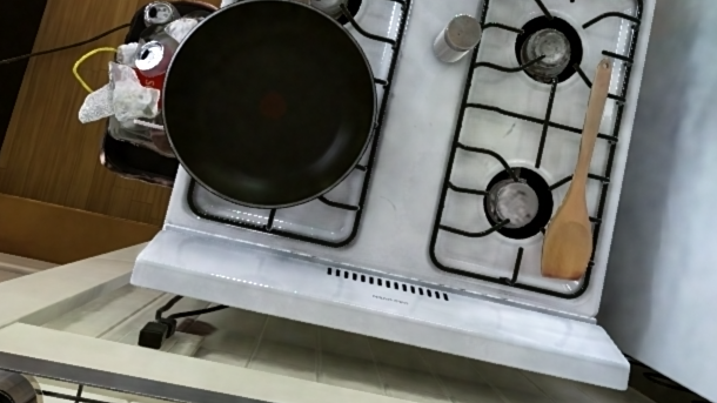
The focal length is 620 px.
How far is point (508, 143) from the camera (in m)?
0.90
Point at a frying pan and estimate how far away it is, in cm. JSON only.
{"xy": [261, 135], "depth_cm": 81.4}
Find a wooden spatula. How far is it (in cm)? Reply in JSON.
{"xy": [563, 233], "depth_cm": 84.1}
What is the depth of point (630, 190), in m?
1.02
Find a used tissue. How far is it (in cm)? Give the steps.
Pixel: (111, 99)
Edge pixels: (91, 92), (159, 90)
Size in pixels = √((159 - 91)² + (92 - 90)²) = 68 px
Physical size ≈ 10.9 cm
Distance from the camera = focal length × physical size / size in pixels = 620 × 10.9 / 68 = 99.4 cm
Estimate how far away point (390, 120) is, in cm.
86.5
